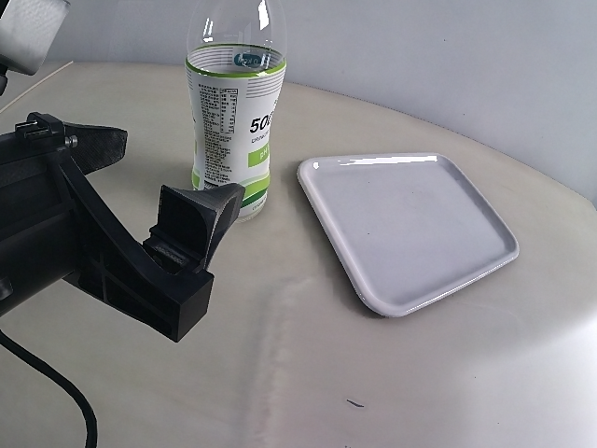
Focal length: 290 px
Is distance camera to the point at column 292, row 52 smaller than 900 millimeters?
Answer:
yes
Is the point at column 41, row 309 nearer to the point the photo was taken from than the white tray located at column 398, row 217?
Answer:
yes
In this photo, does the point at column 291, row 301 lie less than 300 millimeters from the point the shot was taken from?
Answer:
yes
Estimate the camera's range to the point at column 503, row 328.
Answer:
approximately 236 millimeters
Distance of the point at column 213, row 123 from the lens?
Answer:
approximately 184 millimeters
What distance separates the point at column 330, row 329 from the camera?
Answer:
approximately 213 millimeters
